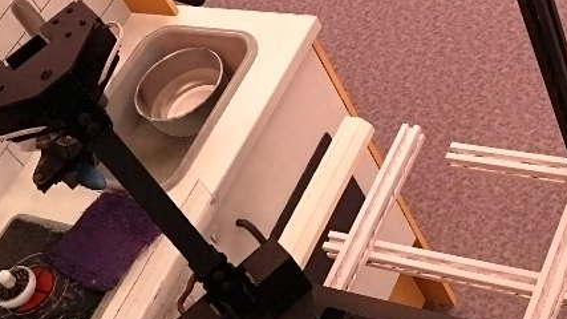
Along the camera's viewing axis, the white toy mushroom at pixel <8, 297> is 111cm out.
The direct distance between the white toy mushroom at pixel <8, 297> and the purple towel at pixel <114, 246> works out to 12cm.
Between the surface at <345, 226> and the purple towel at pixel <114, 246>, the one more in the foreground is the purple towel at pixel <114, 246>.
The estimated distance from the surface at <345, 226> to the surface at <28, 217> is 40cm.
